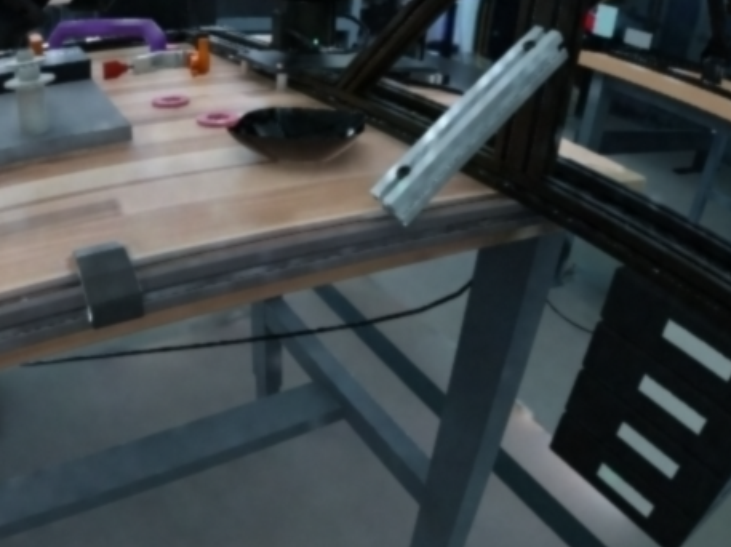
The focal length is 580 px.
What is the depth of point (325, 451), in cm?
124.2
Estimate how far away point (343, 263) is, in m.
0.308
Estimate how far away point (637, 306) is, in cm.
31.2
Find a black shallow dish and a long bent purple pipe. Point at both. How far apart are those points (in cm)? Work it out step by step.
Black shallow dish: at (274, 133), depth ~ 41.2 cm
Long bent purple pipe: at (146, 24), depth ~ 63.5 cm
Gap in the image plane ~ 34.1 cm
Depth gap = 63.5 - 41.2 = 22.3 cm
Straight-line distance = sqrt(gap in the image plane**2 + depth gap**2) = sqrt(34.1**2 + 22.3**2) = 40.7 cm
